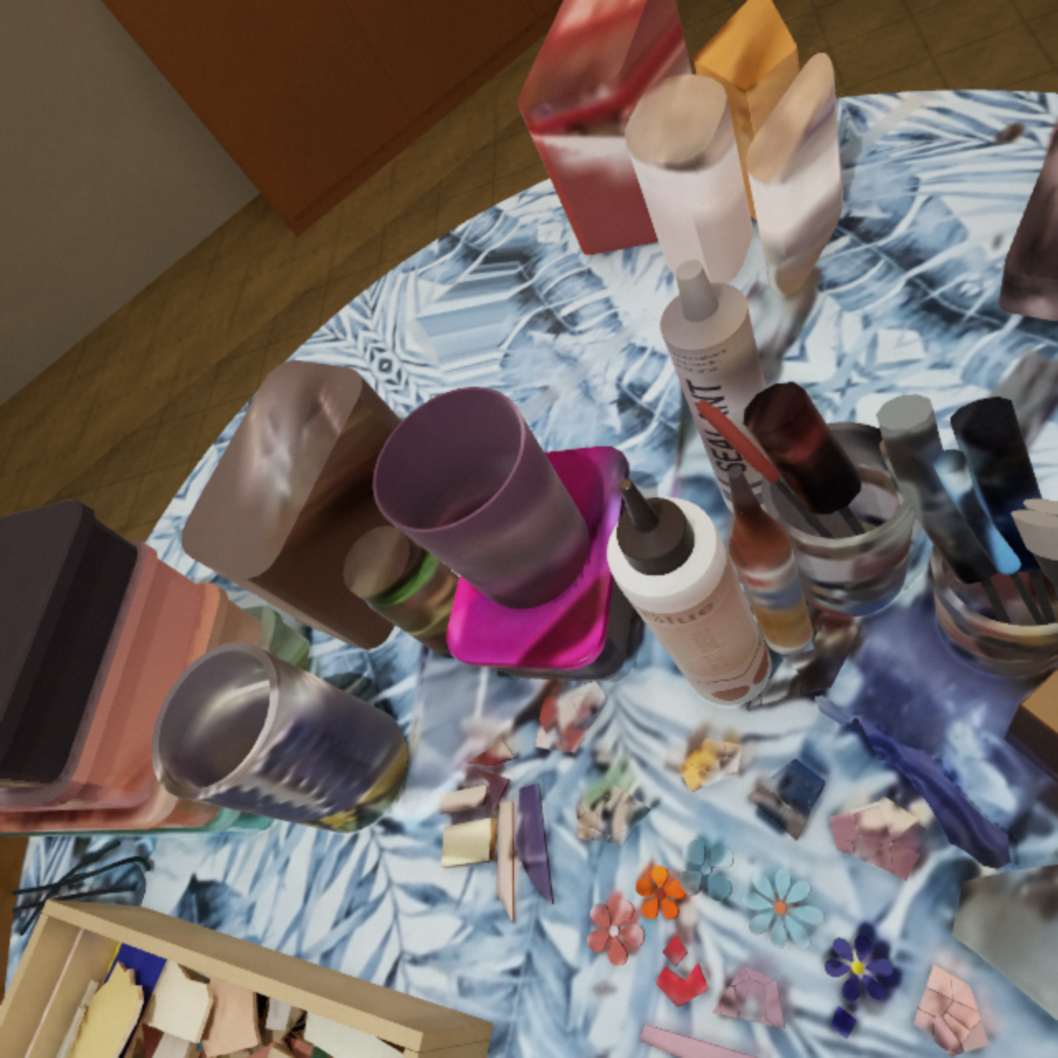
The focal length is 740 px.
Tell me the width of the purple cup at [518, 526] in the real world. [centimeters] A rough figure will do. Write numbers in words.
nine centimetres

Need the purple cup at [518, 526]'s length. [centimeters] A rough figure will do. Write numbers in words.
fifteen centimetres

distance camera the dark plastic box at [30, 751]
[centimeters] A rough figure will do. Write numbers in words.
forty-three centimetres

